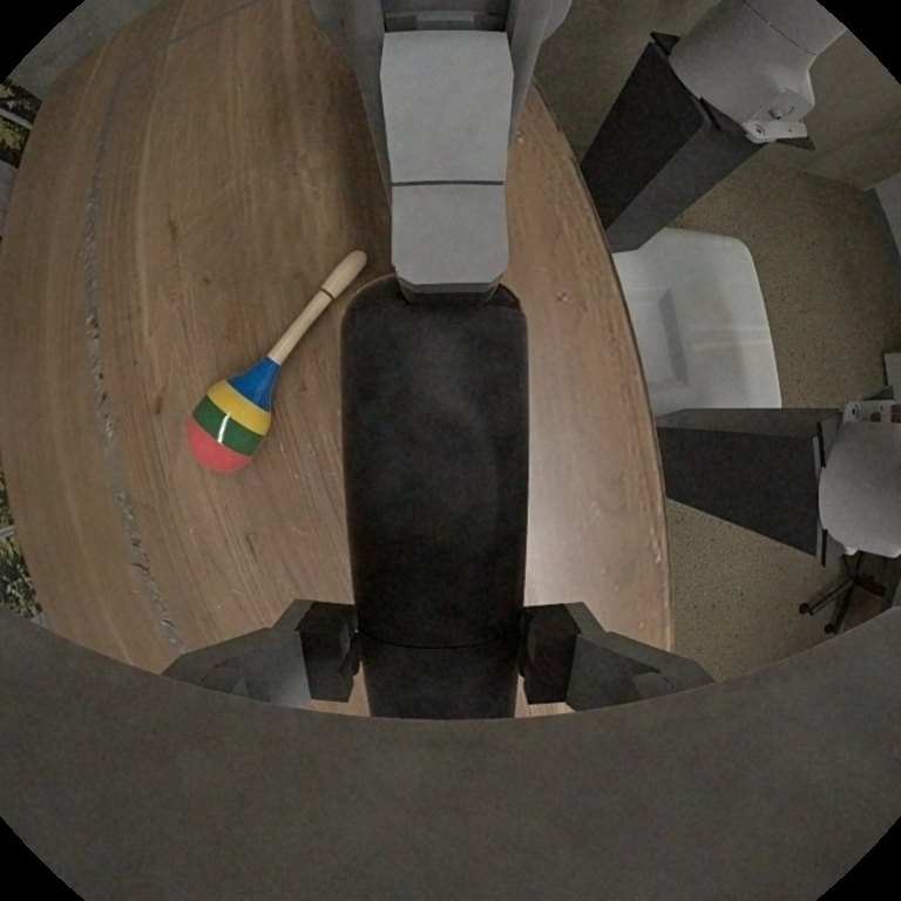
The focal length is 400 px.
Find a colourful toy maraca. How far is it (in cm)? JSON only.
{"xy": [238, 400], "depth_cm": 23.7}
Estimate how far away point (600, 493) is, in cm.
29.3
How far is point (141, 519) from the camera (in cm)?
29.0
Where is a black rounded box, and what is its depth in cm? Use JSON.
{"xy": [463, 472], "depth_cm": 7.5}
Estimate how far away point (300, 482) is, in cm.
28.9
